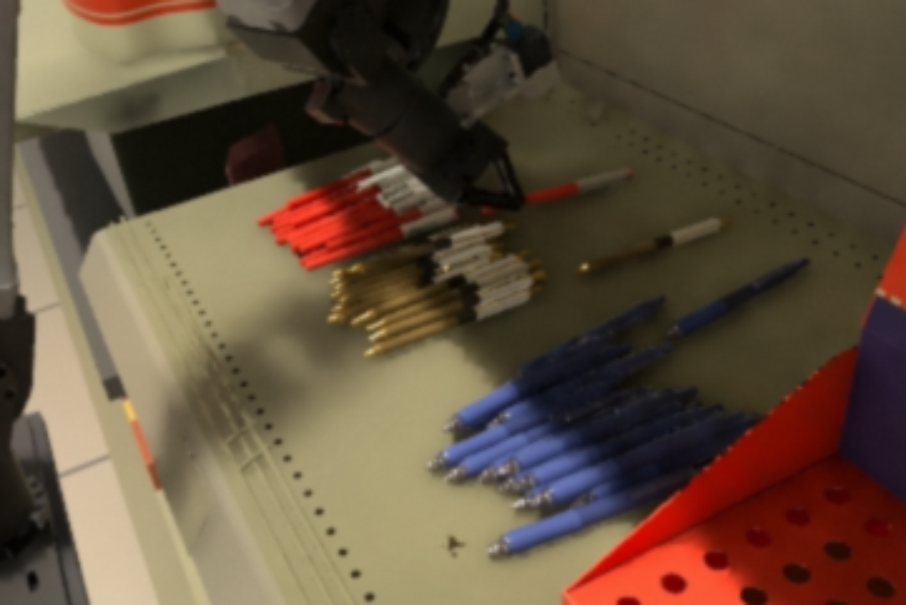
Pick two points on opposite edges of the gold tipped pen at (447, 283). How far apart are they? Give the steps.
Physical size ≈ 14.5 cm
Edges: (359, 320), (529, 251)
Size in pixels = √((529 − 359)² + (320 − 251)²) = 183 px
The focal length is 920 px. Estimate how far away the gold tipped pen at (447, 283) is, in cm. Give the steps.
Depth = focal length × physical size / size in pixels = 920 × 14.5 / 183 = 72.9 cm
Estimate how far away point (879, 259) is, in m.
0.671
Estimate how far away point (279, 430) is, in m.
0.600
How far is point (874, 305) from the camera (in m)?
0.405
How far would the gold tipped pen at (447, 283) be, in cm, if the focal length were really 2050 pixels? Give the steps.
Depth = focal length × physical size / size in pixels = 2050 × 14.5 / 183 = 162.4 cm
